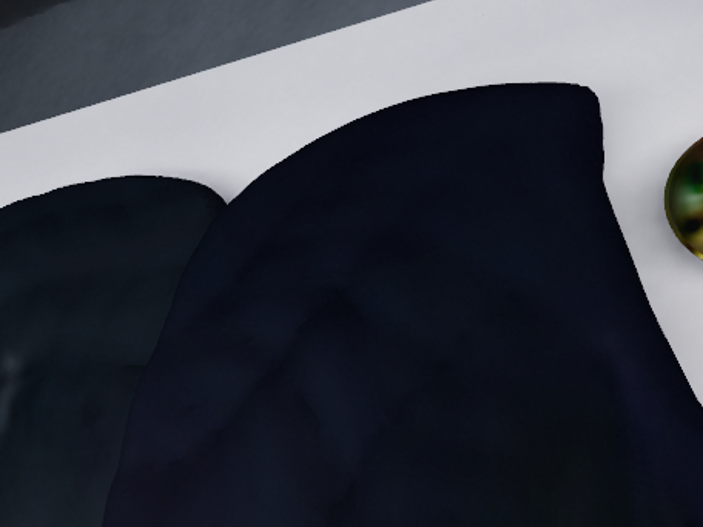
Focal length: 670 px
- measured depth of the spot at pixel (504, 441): 0.49 m.
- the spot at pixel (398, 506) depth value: 0.47 m.
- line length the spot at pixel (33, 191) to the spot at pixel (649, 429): 1.27 m.
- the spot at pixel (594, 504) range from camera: 0.46 m.
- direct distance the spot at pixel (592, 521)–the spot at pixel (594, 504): 0.01 m.
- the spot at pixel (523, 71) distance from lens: 0.87 m.
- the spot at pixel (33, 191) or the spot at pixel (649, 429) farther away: The spot at pixel (33, 191).
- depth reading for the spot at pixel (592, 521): 0.46 m.
